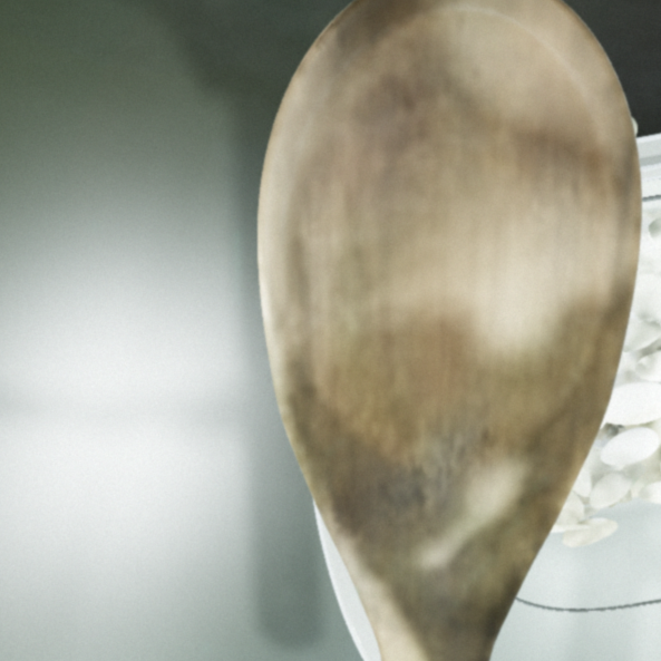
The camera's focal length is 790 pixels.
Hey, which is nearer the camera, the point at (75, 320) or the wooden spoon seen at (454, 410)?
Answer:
The wooden spoon seen at (454, 410)
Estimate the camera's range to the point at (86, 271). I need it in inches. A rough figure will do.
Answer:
10 inches
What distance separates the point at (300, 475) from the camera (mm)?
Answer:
274 millimeters
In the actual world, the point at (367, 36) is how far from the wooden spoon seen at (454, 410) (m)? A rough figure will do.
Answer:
0.05 meters
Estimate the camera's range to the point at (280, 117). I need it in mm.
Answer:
87 millimeters
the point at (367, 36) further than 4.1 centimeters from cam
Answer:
Yes
